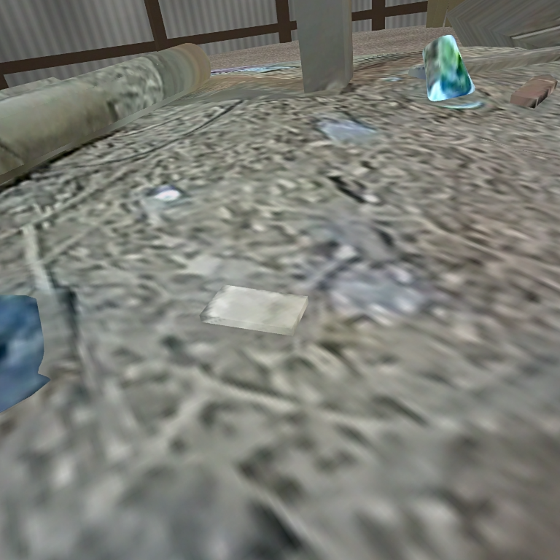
How much farther away does the point at (97,125) sit than the small pale slab located at (286,316) in millimetres?
344 millimeters

Along the viewing direction, how far away is the thick pole located at (178,68) in millimetres?
715 millimeters

Find the distance between the reddish-brown block located at (537,85) and the camera. Give it in millimetres.
483 millimeters

Which is farther out, the point at (176,71) or the point at (10,370)?
the point at (176,71)

The point at (448,73) further away than the point at (86,122)? Reply YES or NO.
NO

distance from the thick pole located at (178,68) to the small pale slab located at (286,316) in millimetres?
669 millimeters

For the point at (224,293) and the point at (5,145), which is farther from the camera?
the point at (5,145)

